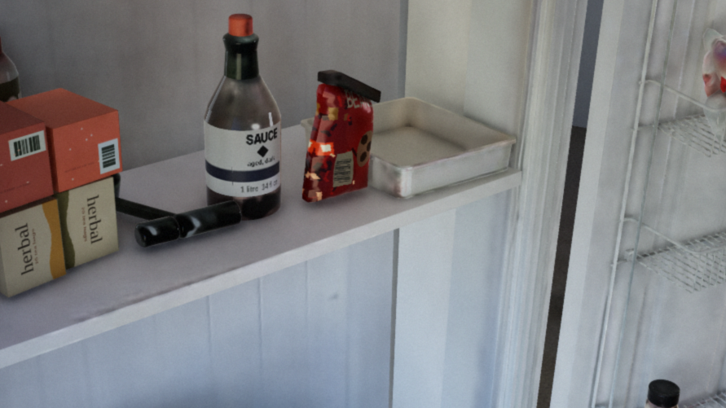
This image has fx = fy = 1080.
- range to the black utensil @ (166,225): 117 cm
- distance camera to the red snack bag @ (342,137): 125 cm
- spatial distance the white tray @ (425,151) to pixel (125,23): 41 cm
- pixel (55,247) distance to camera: 110 cm
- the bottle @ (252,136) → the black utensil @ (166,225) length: 13 cm
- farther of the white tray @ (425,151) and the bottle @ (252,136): the white tray
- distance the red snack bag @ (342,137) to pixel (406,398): 65 cm
